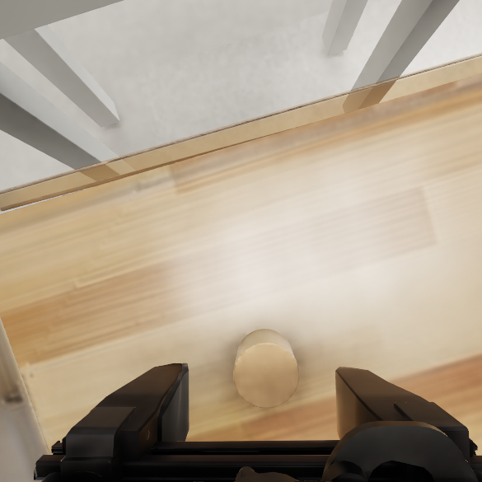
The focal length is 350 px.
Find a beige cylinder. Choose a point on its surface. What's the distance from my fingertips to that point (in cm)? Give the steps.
Where the fingertips would meet: at (261, 394), depth ≈ 12.2 cm
Beige cylinder: at (255, 367), depth ≈ 14.5 cm
Ahead = object depth - fingertip depth = 14.5 - 12.2 = 2.3 cm
Right of the fingertips ≈ -0.2 cm
Down from the fingertips ≈ -0.4 cm
Total distance = sqrt(ahead^2 + right^2 + down^2) = sqrt(2.3^2 + (-0.2)^2 + (-0.4)^2) = 2.3 cm
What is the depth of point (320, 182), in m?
0.17
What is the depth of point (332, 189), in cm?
17.1
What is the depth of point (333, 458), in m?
0.07
